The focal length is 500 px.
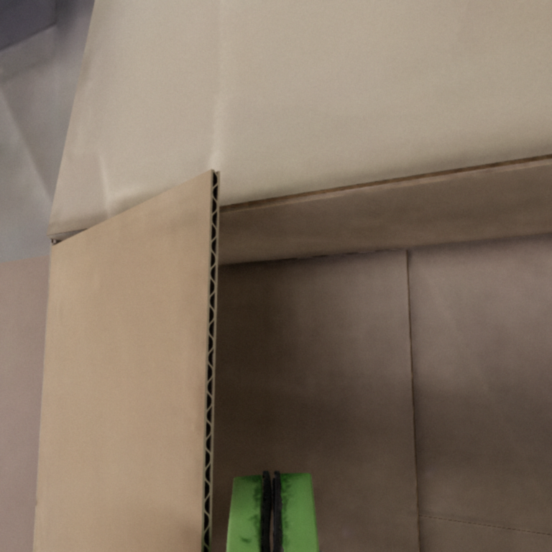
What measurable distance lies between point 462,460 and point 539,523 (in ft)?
0.116

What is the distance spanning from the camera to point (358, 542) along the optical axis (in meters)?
0.232

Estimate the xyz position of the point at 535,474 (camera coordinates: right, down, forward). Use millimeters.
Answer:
(106, 81, 205)

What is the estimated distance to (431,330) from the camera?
230mm

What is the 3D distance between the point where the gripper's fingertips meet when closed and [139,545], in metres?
0.037

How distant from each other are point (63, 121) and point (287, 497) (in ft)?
6.218

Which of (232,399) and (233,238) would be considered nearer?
(233,238)

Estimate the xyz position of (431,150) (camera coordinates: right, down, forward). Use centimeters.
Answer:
(4.4, -3.5, 14.1)

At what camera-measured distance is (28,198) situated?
70.78 inches

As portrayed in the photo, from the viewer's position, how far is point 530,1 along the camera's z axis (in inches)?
5.50

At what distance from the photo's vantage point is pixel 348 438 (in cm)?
23.9

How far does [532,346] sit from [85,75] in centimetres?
23.1

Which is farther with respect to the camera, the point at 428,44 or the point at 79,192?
the point at 79,192

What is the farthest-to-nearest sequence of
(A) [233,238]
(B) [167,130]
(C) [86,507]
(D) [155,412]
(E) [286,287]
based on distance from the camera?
(E) [286,287] > (A) [233,238] > (B) [167,130] > (C) [86,507] > (D) [155,412]

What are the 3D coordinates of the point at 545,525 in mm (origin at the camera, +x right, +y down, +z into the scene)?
(108, 100, 201)

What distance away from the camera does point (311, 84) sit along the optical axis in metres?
0.167

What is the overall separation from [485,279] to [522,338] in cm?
2.9

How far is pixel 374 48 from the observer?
16.0 centimetres

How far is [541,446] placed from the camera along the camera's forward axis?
0.205m

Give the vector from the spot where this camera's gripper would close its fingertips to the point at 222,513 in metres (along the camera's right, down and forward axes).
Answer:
(-0.027, 0.065, 0.136)

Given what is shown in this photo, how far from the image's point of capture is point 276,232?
0.207 m

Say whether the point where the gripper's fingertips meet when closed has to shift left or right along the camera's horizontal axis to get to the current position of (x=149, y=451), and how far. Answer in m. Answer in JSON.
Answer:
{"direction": "left", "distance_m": 0.033}

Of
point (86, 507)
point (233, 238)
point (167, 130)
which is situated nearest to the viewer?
point (86, 507)

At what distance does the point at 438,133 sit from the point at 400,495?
16.2 cm

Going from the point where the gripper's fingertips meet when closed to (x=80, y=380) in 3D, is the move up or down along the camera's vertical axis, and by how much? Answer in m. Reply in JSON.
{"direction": "up", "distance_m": 0.024}

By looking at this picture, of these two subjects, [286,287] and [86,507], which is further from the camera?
[286,287]

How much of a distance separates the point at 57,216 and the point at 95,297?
59mm
